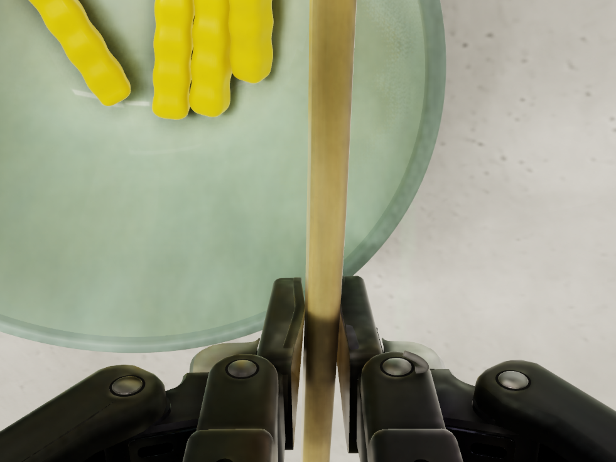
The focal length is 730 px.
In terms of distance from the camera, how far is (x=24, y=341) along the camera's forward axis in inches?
13.36

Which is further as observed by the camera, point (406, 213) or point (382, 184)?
point (406, 213)

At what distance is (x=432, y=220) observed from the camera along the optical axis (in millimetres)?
299

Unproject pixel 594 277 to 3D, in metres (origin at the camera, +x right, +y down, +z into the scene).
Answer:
(0.126, 0.020, 0.319)

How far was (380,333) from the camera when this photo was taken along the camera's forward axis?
1.112 ft

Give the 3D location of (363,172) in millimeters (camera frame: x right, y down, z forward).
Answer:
(16, -17, 205)

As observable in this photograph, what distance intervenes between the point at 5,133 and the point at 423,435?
0.614 feet

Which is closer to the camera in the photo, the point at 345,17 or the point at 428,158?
the point at 345,17

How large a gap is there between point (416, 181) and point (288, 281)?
1.75 inches

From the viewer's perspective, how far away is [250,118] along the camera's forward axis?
24.6cm

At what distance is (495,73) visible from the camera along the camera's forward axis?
26.0 centimetres

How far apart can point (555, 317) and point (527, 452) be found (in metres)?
0.23

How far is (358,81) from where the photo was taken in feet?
0.69

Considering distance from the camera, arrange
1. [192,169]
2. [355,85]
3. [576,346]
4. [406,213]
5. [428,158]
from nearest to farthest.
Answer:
[428,158]
[355,85]
[192,169]
[406,213]
[576,346]

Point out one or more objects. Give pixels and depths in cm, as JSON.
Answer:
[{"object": "wooden spoon", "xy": [333, 66], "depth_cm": 11.5}]

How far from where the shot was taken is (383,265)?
314 millimetres

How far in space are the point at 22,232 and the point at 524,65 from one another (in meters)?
0.18

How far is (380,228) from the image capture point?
0.629 ft
